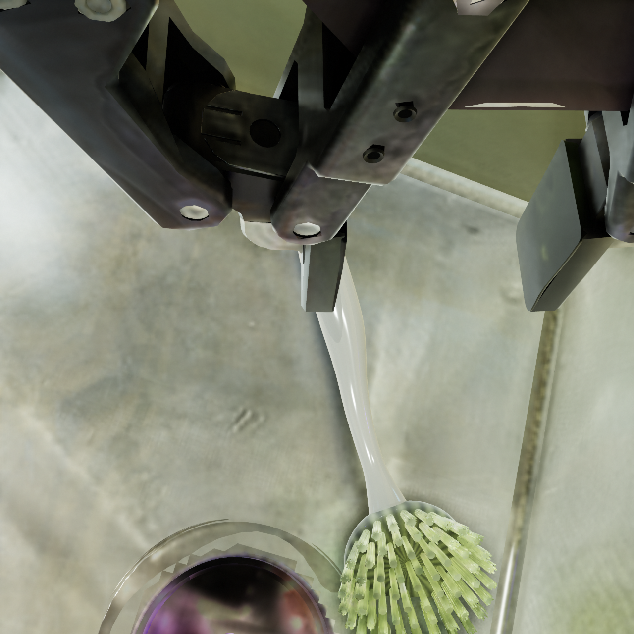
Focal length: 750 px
Straight-line distance, the green scrub brush at (391,547) to pixel (353,620): 3.5 cm.
Subtracting the depth of pixel (92,47) from that of pixel (203,615) gives 25.5 cm.
The estimated depth of pixel (289,442) from the camera is 34.9 cm.
